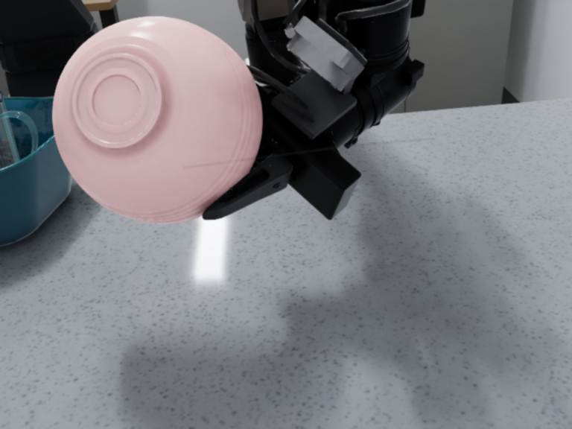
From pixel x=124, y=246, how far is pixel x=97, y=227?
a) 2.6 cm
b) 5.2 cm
b)

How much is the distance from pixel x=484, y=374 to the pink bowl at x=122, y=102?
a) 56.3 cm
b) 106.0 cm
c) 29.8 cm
c)

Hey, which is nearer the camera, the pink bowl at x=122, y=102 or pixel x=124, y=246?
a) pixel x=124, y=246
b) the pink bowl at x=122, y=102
b)

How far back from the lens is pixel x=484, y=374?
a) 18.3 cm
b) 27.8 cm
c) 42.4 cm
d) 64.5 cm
c)

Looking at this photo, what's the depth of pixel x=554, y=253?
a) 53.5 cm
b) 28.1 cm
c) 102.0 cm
a)

